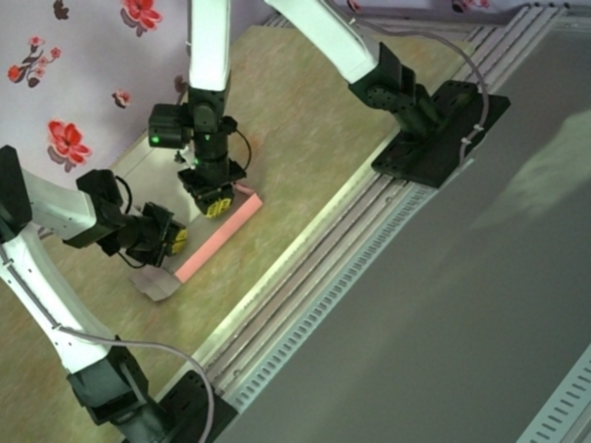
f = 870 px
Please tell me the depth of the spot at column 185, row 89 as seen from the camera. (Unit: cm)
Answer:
149 cm
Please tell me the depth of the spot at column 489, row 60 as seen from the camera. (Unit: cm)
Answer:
144 cm
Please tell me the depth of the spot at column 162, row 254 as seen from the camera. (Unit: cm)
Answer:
145 cm
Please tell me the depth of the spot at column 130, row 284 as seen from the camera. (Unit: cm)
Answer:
154 cm
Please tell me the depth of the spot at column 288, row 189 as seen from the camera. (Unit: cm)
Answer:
148 cm
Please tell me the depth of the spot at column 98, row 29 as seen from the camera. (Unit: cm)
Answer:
184 cm
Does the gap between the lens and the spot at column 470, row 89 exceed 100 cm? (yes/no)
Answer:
yes
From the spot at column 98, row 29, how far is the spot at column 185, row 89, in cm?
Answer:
46 cm
